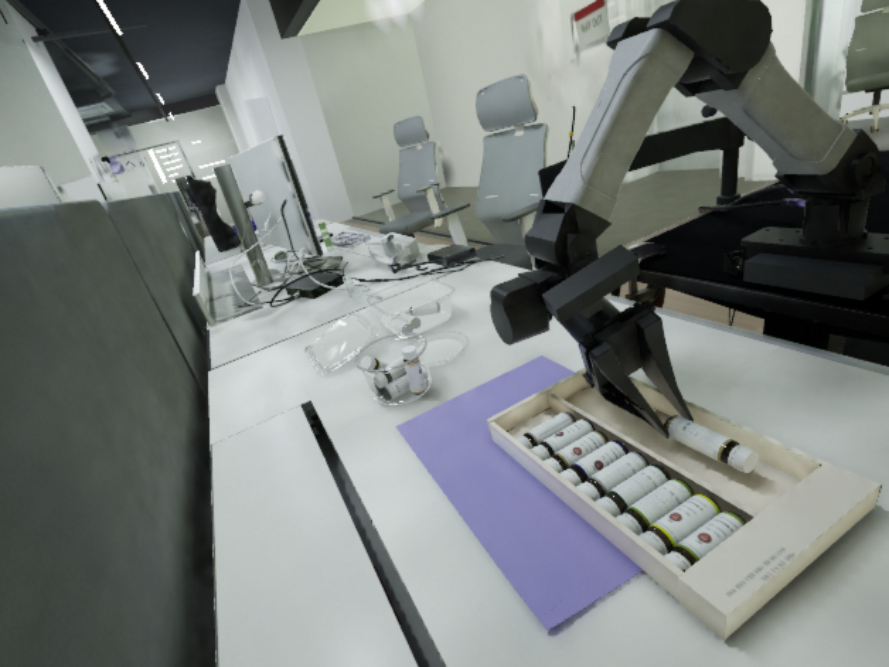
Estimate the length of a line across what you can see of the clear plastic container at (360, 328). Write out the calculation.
Physical size ≈ 34.1 cm
Endpoints: (306, 352), (454, 288)
Size in pixels = √((454 - 306)² + (352 - 288)²) = 161 px
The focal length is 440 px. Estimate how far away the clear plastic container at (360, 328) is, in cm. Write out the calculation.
Distance = focal length × physical size / size in pixels = 440 × 34.1 / 161 = 93.2 cm
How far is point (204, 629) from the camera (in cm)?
47.3
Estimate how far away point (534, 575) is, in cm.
37.9
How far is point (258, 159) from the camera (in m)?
1.445
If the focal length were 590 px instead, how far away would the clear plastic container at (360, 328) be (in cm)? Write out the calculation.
Distance = focal length × physical size / size in pixels = 590 × 34.1 / 161 = 125.0 cm
